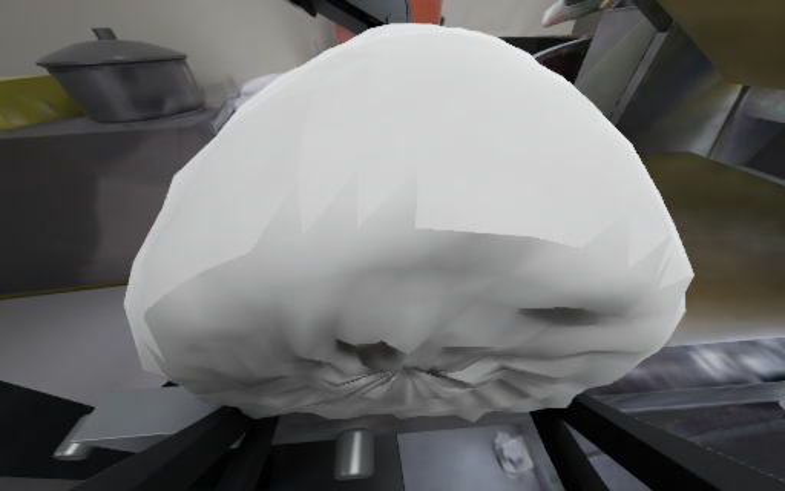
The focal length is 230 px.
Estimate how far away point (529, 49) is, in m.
1.02
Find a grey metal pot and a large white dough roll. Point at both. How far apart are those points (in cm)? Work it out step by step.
Grey metal pot: pixel (117, 83), depth ≈ 73.4 cm
Large white dough roll: pixel (479, 255), depth ≈ 3.1 cm
Difference across the image ≈ 104.1 cm
Depth difference = 73.4 - 3.1 = 70.3 cm
Total distance = √(difference across the image² + depth difference²) = √(104.1² + 70.3²) = 125.6 cm
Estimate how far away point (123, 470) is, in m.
0.05
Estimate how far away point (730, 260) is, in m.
0.20
